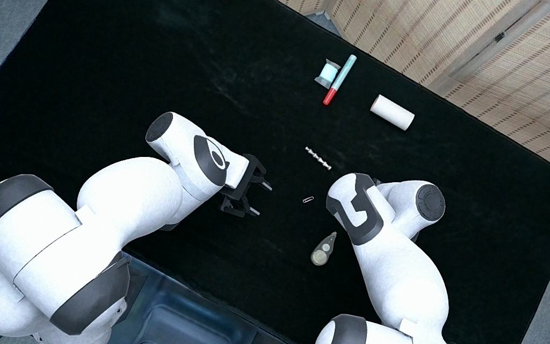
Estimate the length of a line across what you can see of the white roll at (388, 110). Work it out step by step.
Actual size ≈ 10.4 cm
Opposite edges: (374, 102), (410, 123)
Size in the image = sqrt((410 - 374)^2 + (123 - 102)^2) = 42 px
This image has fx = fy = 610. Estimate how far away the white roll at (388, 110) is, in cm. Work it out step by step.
Distance from the camera = focal length * actual size / size in the image = 610 * 10.4 / 42 = 151.0 cm
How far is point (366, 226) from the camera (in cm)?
97.2
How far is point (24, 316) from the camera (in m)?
0.778
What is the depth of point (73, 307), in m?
0.718
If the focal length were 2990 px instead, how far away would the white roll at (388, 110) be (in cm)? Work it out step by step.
Distance from the camera = focal length * actual size / size in the image = 2990 * 10.4 / 42 = 740.4 cm
